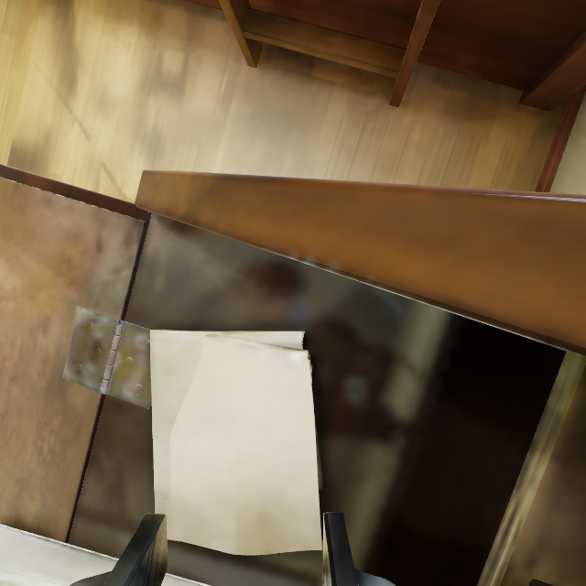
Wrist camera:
[request] does the spot at (11, 224) fall within 52 centimetres of gripper tips
[reply] yes
[request] fingertips to the spot at (79, 497) under 6.3 centimetres?
[reply] no
[request] How far forward of the tool tip is the spot at (83, 511), along the tool axis in centimeters? Digits only.
[reply] 8.1
[request] How far to the side of the end effector does the spot at (83, 511) lie in centimeters? Digits only. Count right as positive.
[reply] -10.5
